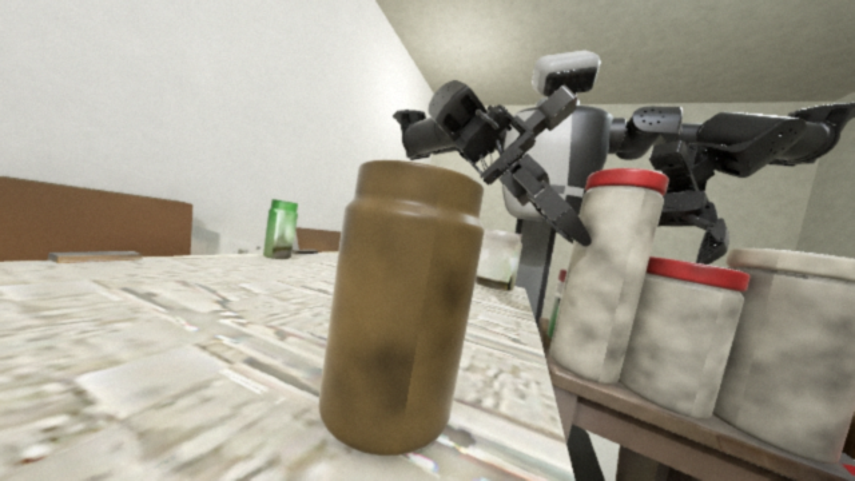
1. So how long's the jar at pixel x=628, y=201?
10.5 inches
2. Which is nearer in depth, the green container at pixel x=281, y=221 or the jar at pixel x=628, y=201?
the jar
3. Work out how far the edge bracket at pixel x=54, y=258 is from the camera's viewpoint.
12.7 inches
